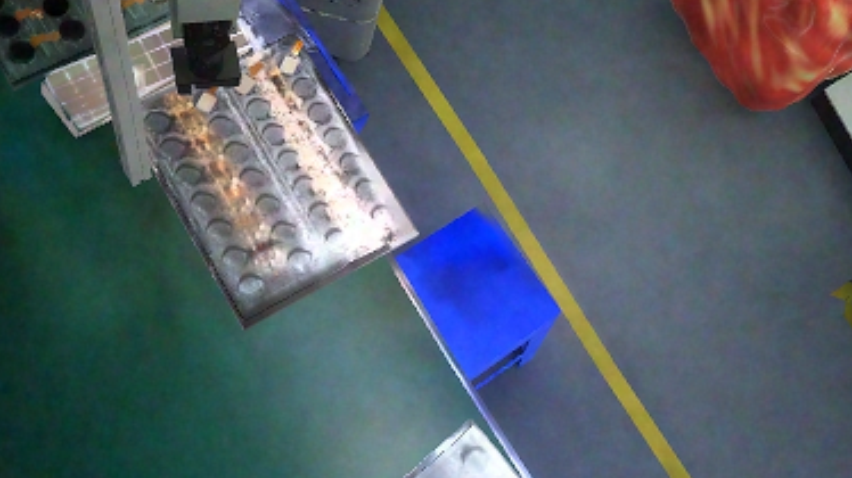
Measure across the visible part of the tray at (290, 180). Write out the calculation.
Physical size: about 32.7 cm
Opposite edges: (182, 222), (352, 125)
Size in the image = sqrt((352 - 182)^2 + (222 - 125)^2) = 196 px
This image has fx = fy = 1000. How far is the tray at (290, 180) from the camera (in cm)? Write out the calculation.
Distance = focal length * physical size / size in the image = 1000 * 32.7 / 196 = 166.8 cm
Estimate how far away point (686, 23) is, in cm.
278.6
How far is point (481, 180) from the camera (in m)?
2.56
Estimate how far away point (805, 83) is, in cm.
262.3
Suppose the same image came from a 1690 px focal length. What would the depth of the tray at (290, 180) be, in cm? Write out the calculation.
Distance = focal length * physical size / size in the image = 1690 * 32.7 / 196 = 282.0 cm
